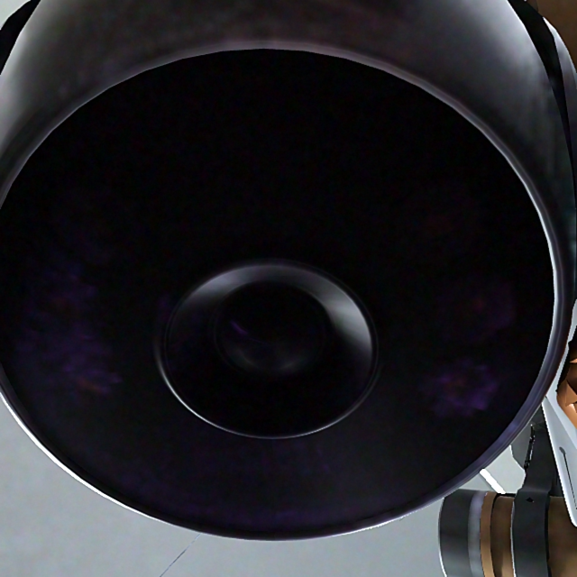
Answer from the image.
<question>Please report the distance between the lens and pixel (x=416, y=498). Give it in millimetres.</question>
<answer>72 millimeters.</answer>
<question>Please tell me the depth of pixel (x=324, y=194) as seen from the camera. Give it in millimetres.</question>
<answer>52 millimeters.</answer>
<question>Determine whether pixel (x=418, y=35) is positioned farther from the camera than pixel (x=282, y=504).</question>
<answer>No.</answer>
